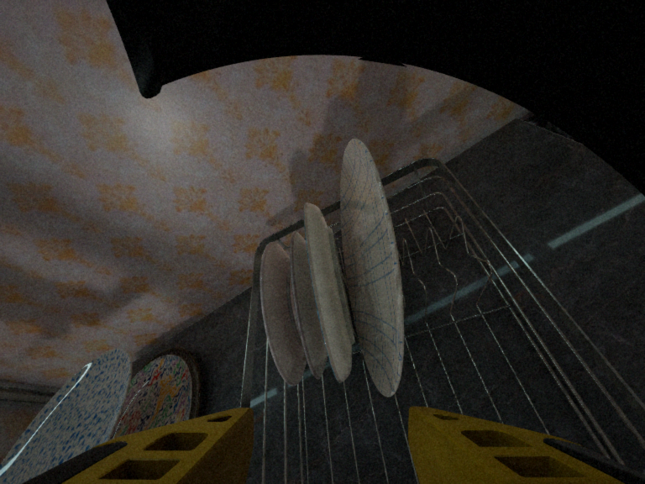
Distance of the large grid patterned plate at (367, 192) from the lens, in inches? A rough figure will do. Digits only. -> 10
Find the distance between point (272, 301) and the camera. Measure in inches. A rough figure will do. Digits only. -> 10
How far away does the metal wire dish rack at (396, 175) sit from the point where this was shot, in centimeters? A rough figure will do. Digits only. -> 36
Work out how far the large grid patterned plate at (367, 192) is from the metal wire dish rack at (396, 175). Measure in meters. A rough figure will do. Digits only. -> 0.14
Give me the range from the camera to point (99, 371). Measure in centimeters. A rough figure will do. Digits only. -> 41
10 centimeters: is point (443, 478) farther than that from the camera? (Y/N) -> N
